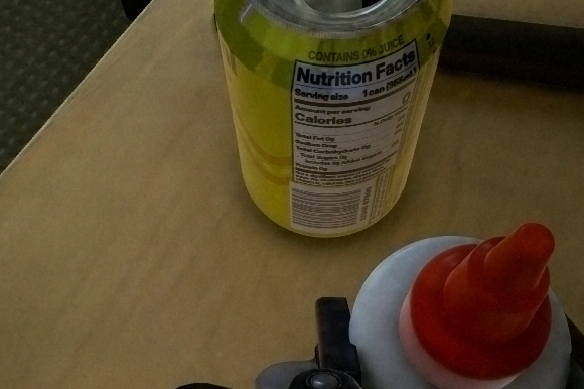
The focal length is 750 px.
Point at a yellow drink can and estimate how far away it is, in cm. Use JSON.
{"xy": [359, 36], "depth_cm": 18.4}
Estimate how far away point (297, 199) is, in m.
0.258
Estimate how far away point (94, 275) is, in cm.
29.1
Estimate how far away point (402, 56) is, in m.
0.192
